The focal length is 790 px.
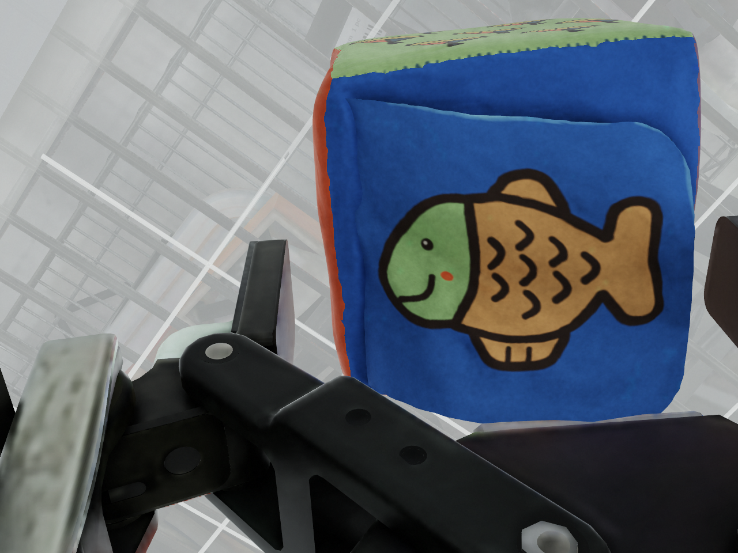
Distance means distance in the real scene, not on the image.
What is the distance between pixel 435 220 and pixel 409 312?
0.020 metres

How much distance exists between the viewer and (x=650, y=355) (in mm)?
155

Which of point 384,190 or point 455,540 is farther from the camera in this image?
point 384,190

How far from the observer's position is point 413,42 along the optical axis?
0.592ft

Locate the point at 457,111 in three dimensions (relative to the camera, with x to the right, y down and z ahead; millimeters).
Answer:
(18, -33, 158)

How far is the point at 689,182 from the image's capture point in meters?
0.152

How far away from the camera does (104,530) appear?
0.315ft

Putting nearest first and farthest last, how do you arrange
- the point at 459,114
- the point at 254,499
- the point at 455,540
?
1. the point at 455,540
2. the point at 254,499
3. the point at 459,114

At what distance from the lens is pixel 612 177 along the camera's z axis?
151 mm

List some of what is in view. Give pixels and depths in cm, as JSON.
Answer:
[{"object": "cube", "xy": [533, 144], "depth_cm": 15.2}]

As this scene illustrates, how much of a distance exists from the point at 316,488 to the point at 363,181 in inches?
3.09

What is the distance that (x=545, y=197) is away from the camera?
0.499ft

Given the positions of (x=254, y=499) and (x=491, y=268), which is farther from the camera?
(x=491, y=268)

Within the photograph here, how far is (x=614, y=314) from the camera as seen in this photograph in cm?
15.4

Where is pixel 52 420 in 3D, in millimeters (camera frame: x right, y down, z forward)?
(-38, 17, 95)

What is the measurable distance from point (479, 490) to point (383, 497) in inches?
0.40

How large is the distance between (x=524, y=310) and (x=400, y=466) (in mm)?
77

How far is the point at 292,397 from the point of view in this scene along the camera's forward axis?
0.104m
